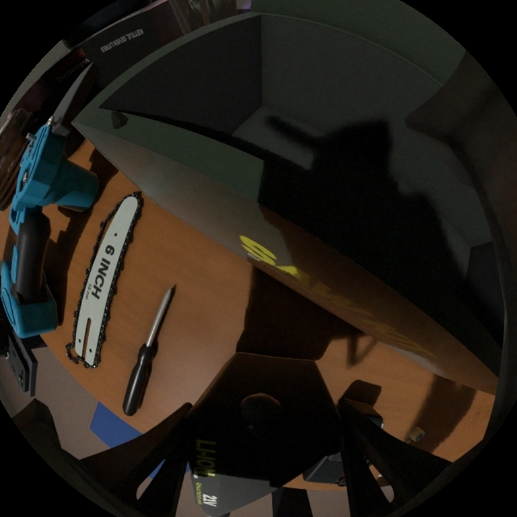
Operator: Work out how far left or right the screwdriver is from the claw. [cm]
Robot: About 11.1 centimeters left.
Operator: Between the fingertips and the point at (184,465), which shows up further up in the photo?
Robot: In the photo, the fingertips appear further up.
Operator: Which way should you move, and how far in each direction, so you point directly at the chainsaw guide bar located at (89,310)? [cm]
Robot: Slide 18.1 centimeters left and 0.9 centimeters up.
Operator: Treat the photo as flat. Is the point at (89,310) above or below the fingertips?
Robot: In the photo, the point at (89,310) is above the fingertips.
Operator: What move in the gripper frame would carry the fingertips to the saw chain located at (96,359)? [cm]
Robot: It's 17.3 centimeters left, 3.9 centimeters down and 5.2 centimeters forward.
